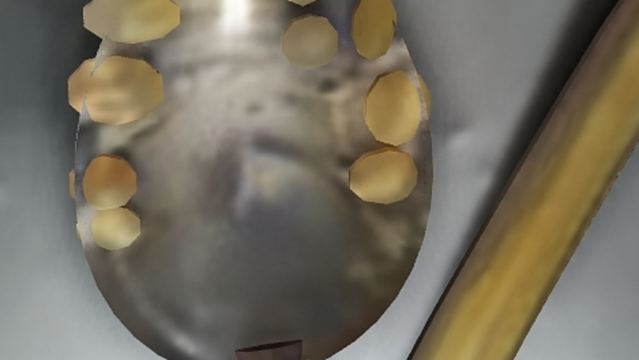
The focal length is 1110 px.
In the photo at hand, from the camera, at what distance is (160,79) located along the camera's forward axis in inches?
5.41

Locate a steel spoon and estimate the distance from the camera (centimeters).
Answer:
(190, 161), 14.9 centimeters

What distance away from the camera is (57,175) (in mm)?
149

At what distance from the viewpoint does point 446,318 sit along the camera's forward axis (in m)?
0.170

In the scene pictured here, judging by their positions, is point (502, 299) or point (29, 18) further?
point (502, 299)

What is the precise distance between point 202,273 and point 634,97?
2.57 inches

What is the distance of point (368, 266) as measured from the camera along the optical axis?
0.511 ft

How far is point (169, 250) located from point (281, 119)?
23 millimetres

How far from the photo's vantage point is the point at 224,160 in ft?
0.496

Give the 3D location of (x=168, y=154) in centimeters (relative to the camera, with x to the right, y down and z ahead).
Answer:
(-2.0, -0.3, 14.7)

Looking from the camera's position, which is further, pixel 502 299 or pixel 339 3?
pixel 502 299

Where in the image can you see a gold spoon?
[634, 85]

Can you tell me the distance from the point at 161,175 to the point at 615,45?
2.53 inches

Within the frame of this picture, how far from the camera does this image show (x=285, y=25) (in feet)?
0.471

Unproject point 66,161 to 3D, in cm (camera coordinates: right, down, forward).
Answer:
(-3.4, -0.2, 14.8)

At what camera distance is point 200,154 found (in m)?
0.150

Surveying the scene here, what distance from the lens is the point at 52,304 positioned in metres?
0.156
